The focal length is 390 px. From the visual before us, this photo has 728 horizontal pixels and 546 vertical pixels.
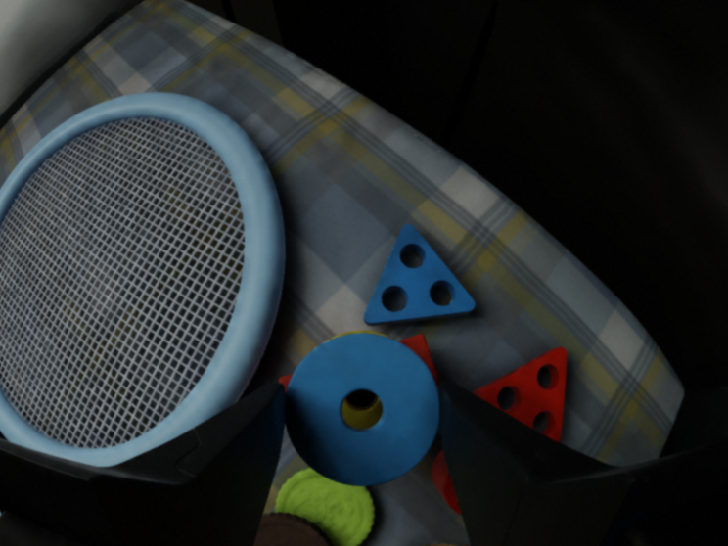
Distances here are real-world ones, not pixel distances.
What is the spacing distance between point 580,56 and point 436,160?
43.0cm

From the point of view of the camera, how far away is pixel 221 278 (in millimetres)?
184

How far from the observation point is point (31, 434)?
141 millimetres

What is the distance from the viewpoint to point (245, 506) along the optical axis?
69 mm

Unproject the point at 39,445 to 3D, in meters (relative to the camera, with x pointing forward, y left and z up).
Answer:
(0.138, 0.168, -0.090)

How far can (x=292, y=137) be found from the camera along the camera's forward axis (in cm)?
20.7

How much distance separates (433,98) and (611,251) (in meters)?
0.479

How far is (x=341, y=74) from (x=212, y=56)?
81.6 cm

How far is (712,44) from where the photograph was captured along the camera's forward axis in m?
0.270

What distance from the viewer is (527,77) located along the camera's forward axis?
53.0 cm

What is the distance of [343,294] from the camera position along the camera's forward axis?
18.2cm

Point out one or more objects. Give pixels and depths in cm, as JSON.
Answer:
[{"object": "blue racket", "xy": [256, 325], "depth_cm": 16.0}, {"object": "blue triangle", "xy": [398, 277], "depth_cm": 17.5}, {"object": "blue disc", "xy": [352, 359], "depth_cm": 10.7}]

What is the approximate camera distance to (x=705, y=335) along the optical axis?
610mm

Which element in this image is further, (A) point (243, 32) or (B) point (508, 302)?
(A) point (243, 32)

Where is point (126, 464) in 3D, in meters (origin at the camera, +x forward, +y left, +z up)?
(0.052, 0.040, -0.033)

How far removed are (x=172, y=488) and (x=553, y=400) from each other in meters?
0.164

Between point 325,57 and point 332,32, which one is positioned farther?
point 325,57

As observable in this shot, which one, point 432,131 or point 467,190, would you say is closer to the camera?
point 467,190
